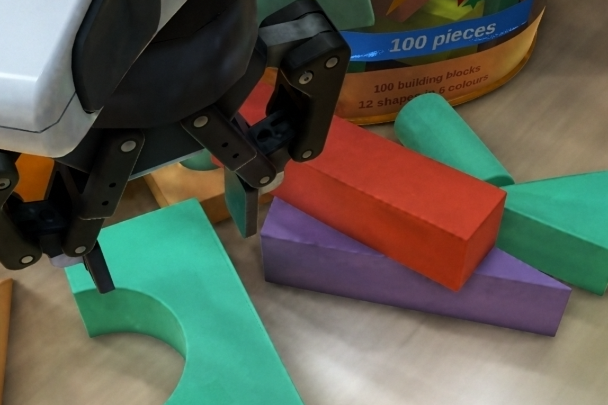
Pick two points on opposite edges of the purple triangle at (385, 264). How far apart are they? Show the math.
Real size ≈ 14.9 cm
Endpoints: (260, 236), (566, 306)
Apparent size = √((566 − 260)² + (306 − 236)²) = 314 px
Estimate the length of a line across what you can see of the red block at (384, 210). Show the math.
Real size ≈ 5.0 cm
Endpoints: (367, 246), (415, 151)
Apparent size = √((415 − 367)² + (246 − 151)²) = 106 px
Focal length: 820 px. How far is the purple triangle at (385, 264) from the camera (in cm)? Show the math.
Distance = focal length × real size / apparent size = 820 × 14.9 / 314 = 38.9 cm
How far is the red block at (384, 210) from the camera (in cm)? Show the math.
Distance = focal length × real size / apparent size = 820 × 5.0 / 106 = 38.7 cm
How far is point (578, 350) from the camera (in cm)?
39.5
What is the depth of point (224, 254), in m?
0.397
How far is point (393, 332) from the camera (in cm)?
40.8
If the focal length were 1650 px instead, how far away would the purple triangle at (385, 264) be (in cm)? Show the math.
Distance = focal length × real size / apparent size = 1650 × 14.9 / 314 = 78.3 cm
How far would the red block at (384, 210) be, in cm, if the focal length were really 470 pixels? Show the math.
Distance = focal length × real size / apparent size = 470 × 5.0 / 106 = 22.2 cm
